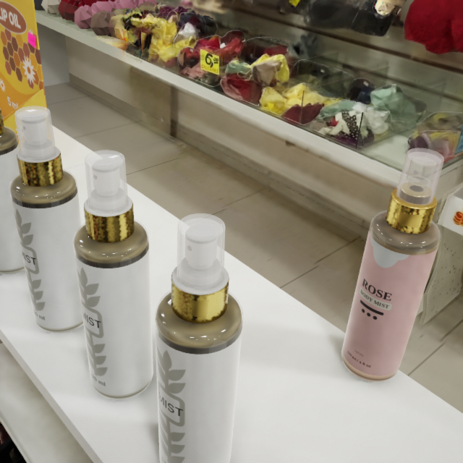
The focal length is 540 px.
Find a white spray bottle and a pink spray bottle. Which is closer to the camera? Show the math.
White spray bottle: at (51, 281), depth: about 37.4 cm
Pink spray bottle: at (414, 245), depth: about 31.6 cm
Compare the depths: 31.6 < 37.4
Answer: pink spray bottle
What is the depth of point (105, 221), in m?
0.288
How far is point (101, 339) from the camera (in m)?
0.325
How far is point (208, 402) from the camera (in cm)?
26.5
